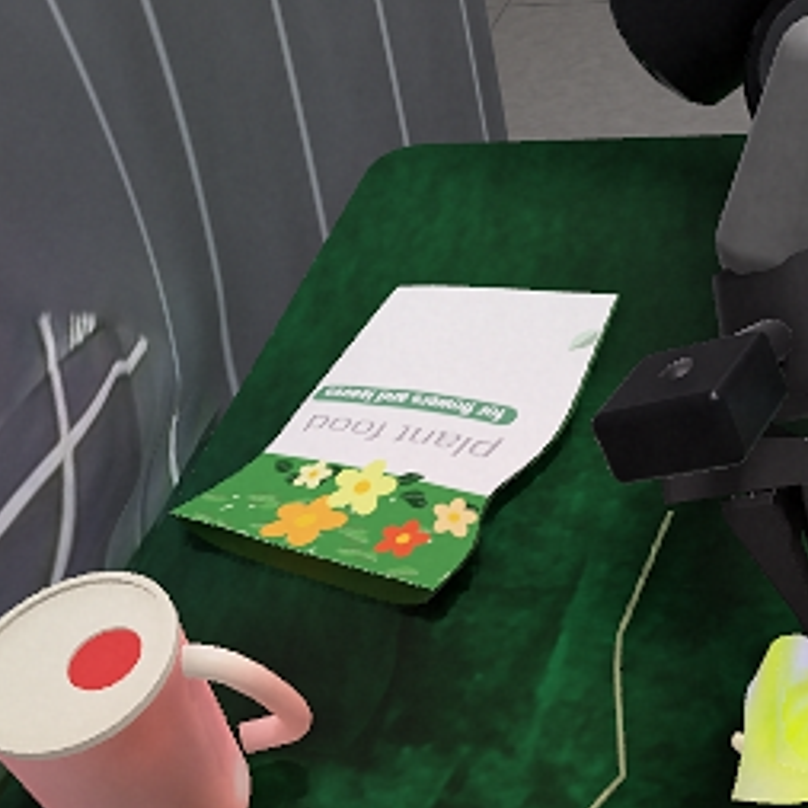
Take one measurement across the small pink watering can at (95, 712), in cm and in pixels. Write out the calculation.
True size ≈ 9.7 cm
Opposite edges: (32, 793), (175, 613)
Size in the image = √((175 - 32)² + (793 - 613)²) = 230 px
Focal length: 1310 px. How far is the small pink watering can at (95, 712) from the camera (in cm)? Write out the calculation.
Distance from the camera = focal length · true size / size in the image = 1310 · 9.7 / 230 = 55.2 cm
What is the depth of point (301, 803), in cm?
62.7
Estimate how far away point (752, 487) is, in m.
0.422
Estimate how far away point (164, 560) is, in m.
0.757
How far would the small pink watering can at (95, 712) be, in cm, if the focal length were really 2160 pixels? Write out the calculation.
Distance from the camera = focal length · true size / size in the image = 2160 · 9.7 / 230 = 91.1 cm
